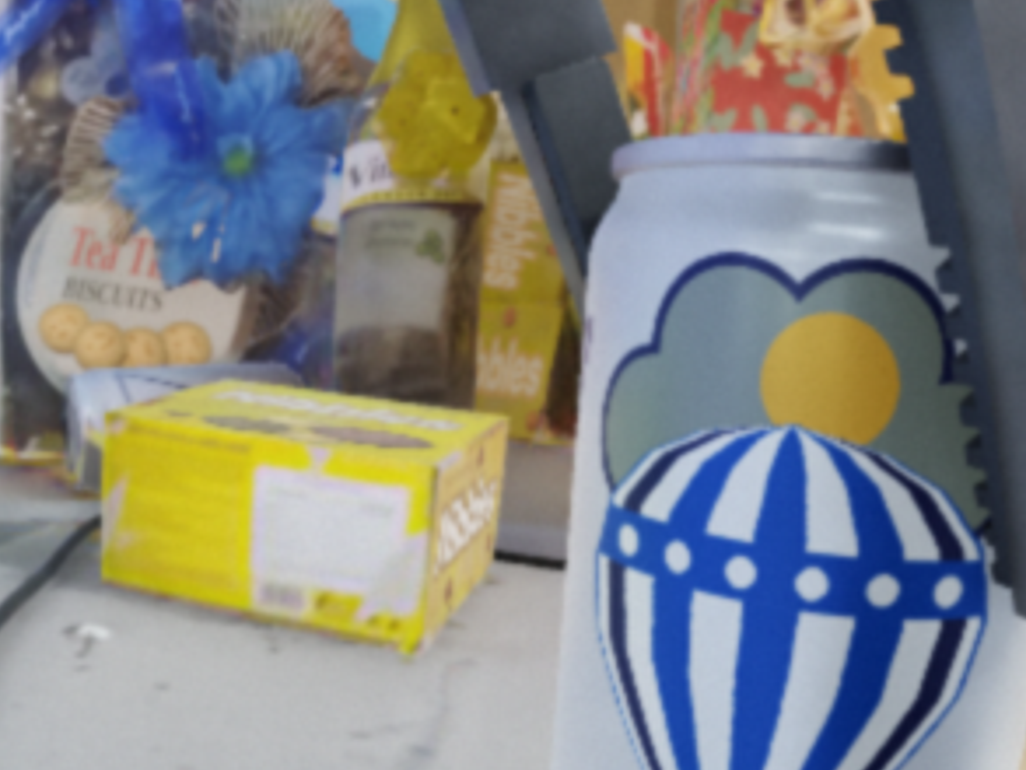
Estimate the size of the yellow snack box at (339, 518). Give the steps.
Actual size ~ 13.5 cm
Edges: (102, 487), (492, 539)
Size in pixels = sqrt((492 - 102)**2 + (539 - 487)**2) = 393 px
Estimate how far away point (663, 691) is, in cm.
9.0
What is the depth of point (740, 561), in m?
0.084
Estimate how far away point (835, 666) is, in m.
0.082
